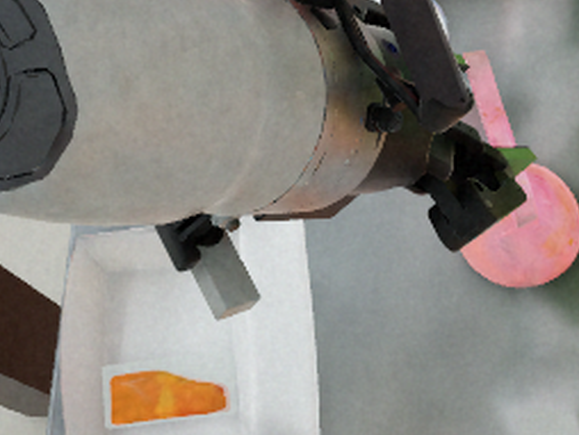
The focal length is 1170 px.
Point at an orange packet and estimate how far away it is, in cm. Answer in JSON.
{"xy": [133, 406], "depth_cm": 84.9}
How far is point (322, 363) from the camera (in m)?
0.86
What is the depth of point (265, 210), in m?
0.43
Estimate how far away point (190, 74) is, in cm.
35.0
